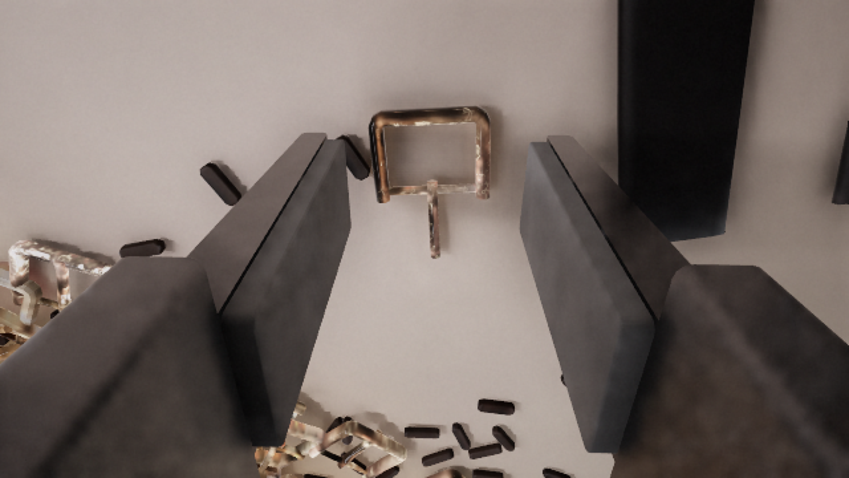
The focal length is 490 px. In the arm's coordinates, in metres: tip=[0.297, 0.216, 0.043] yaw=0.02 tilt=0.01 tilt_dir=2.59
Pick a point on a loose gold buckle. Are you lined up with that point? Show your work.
Loose gold buckle: at (483, 189)
Where the gripper would land: (436, 155)
Gap right in the picture ~ 0.009 m
Gap up in the picture ~ -0.005 m
Picture right, in the arm's axes = (cos(yaw), sin(yaw)) = (cos(0.02), sin(0.02)) = (1.000, 0.020)
Picture up, in the arm's axes = (-sin(yaw), cos(yaw)) = (-0.020, 1.000)
Move = gap right * picture right + gap up * picture up = 0.009 * (1.000, 0.020) + (-0.005) * (-0.020, 1.000) = (0.009, -0.005) m
New position = tip + move = (0.297, 0.216) + (0.009, -0.005) = (0.306, 0.211) m
Distance to move = sqrt(0.009**2 + (-0.005)**2) = 0.010 m
Lined up (within 0.02 m)? 0.010 < 0.02, so yes
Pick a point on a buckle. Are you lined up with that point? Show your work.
Buckle: at (21, 268)
Where the gripper would land: (436, 155)
Gap right in the picture ~ -0.097 m
Gap up in the picture ~ -0.028 m
Picture right, in the arm's axes = (cos(yaw), sin(yaw)) = (cos(0.02), sin(0.02)) = (1.000, 0.020)
Picture up, in the arm's axes = (-sin(yaw), cos(yaw)) = (-0.020, 1.000)
Move = gap right * picture right + gap up * picture up = -0.097 * (1.000, 0.020) + (-0.028) * (-0.020, 1.000) = (-0.096, -0.030) m
New position = tip + move = (0.297, 0.216) + (-0.096, -0.030) = (0.201, 0.186) m
Distance to move = sqrt((-0.096)**2 + (-0.030)**2) = 0.101 m
Lined up (within 0.02 m)? 0.101 >= 0.02, so no
